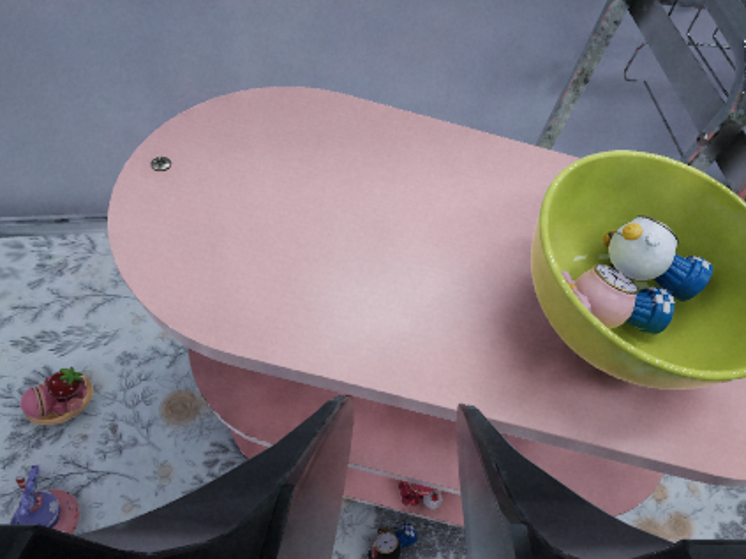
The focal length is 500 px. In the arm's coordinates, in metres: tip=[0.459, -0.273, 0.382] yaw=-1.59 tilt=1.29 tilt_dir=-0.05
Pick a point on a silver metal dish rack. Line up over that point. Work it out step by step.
Silver metal dish rack: at (722, 136)
Spot straight below the gripper: (347, 532)
Gap right in the image: about 0.227 m
Gap up in the image: about 0.227 m
Image right, in the arm's axes = (cos(yaw), sin(yaw)) = (cos(-1.59), sin(-1.59)) = (-0.019, -1.000)
Image up, in the arm's axes = (-sin(yaw), cos(yaw)) = (1.000, -0.019)
Move = gap right * image right + gap up * image up = 0.227 * (-0.019, -1.000) + 0.227 * (1.000, -0.019) = (0.223, -0.231) m
New position = tip + move = (0.459, -0.273) + (0.223, -0.231) = (0.682, -0.504) m
Distance to move = sqrt(0.223^2 + (-0.231)^2) = 0.321 m
Lined up already (within 0.02 m)? 0.321 >= 0.02, so no
